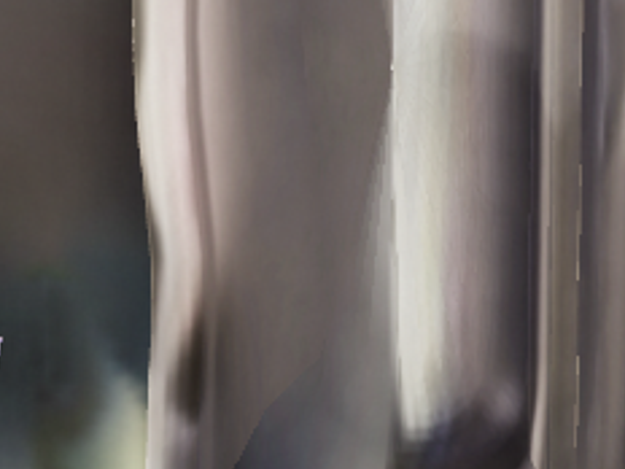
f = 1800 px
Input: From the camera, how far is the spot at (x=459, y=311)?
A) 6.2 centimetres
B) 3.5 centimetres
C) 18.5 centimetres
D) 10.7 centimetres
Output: C)
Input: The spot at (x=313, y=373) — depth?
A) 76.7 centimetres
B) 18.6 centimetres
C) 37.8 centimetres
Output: B)
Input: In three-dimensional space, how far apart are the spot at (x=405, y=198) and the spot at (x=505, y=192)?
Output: 1.0 centimetres
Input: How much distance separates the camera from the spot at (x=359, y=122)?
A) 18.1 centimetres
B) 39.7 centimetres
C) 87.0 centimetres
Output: A)
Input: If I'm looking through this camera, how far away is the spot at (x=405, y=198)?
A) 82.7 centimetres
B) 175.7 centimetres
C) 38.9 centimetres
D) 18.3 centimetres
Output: D)
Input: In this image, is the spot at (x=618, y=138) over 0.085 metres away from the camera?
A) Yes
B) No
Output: A)
